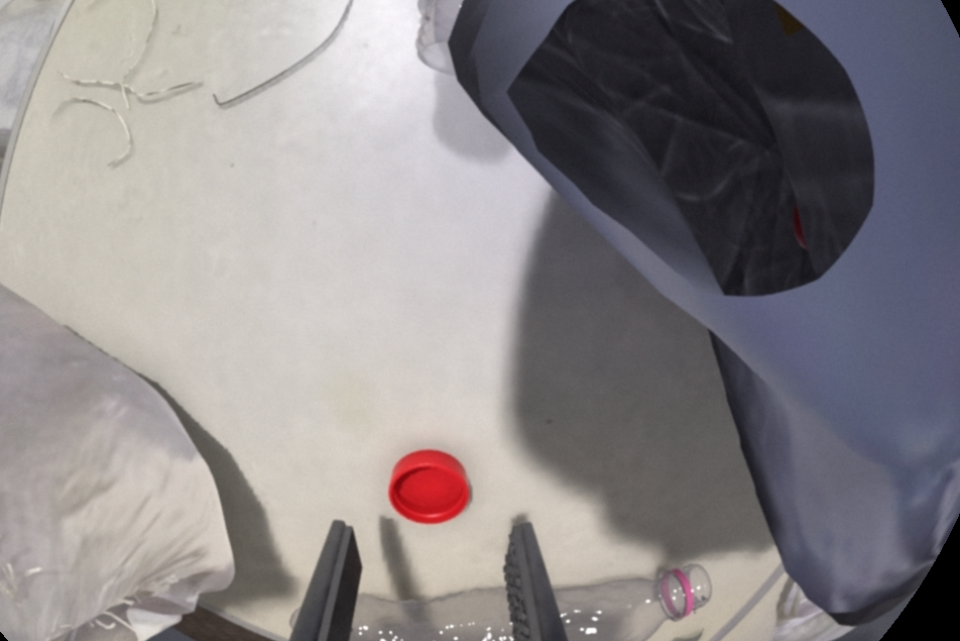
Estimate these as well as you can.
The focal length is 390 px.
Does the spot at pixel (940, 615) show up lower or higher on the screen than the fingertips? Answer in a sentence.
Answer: The spot at pixel (940, 615) is lower in the image.
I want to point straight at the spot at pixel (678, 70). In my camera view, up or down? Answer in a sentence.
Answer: For the fingers to point right at the spot at pixel (678, 70), the wrist-cam view says move up.
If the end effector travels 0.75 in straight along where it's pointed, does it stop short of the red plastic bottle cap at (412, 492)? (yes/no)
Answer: Yes
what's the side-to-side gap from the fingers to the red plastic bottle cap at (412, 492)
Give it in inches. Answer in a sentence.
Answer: Measured sideways from the fingers, the position of the red plastic bottle cap at (412, 492) is 0.3 in left.
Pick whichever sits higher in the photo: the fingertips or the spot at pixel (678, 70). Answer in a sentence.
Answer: In the photo, the spot at pixel (678, 70) appears higher than the fingertips.
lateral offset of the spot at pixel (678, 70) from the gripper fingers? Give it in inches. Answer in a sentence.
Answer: For the fingers to line up with the spot at pixel (678, 70), the hand should shift 3.9 in right.
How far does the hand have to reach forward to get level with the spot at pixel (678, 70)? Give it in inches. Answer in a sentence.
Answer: The along-axis distance from the fingertips to the spot at pixel (678, 70) works out to 2.5 in.
